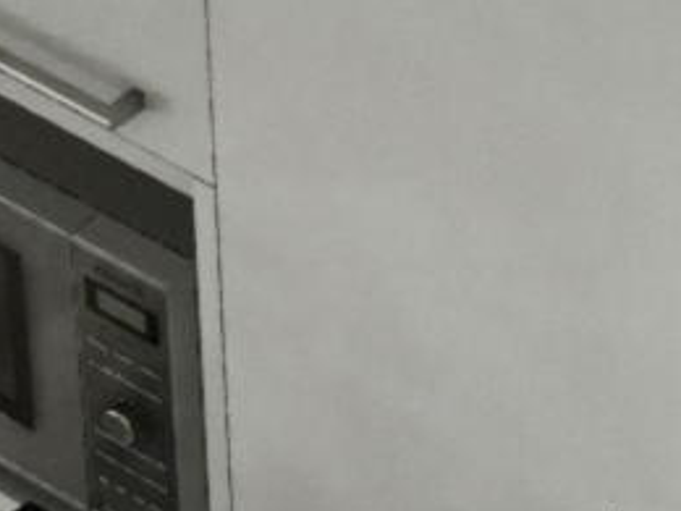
3D dist point (153, 79) to point (153, 289): 0.20 m
sensor-to-point (153, 79) distance: 3.42 m
point (252, 381) depth estimate: 3.53 m
